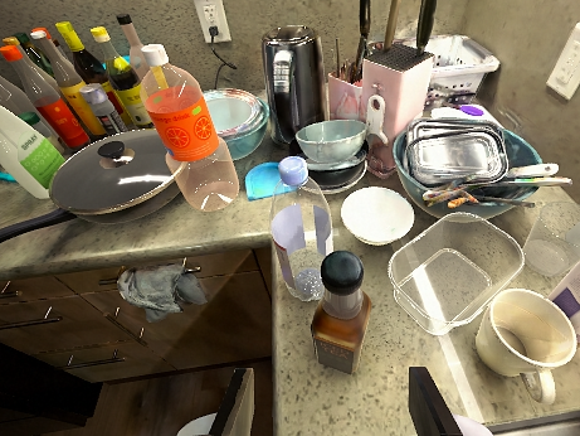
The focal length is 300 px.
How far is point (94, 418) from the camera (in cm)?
111.6
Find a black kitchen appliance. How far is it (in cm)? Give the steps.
Location: (291, 110)
Edge pixels: (265, 86), (324, 80)
Size in the image = √((324 − 265)² + (86 − 80)²) = 59 px
Real size ≈ 13.3 cm
Distance from the camera = focal length × real size ÷ size in the image = 300 × 13.3 ÷ 59 = 67.6 cm
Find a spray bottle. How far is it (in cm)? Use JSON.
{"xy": [15, 139], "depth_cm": 60.6}
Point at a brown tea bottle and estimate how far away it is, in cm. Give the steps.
Location: (350, 316)
Edge pixels: (312, 321), (365, 334)
Size in the image = √((365 − 312)² + (334 − 321)²) = 55 px
Real size ≈ 6.0 cm
Distance from the camera = focal length × real size ÷ size in the image = 300 × 6.0 ÷ 55 = 32.7 cm
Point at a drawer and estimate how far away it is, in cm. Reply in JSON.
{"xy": [19, 323], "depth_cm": 70.1}
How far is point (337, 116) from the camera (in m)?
0.712
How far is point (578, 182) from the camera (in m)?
0.598
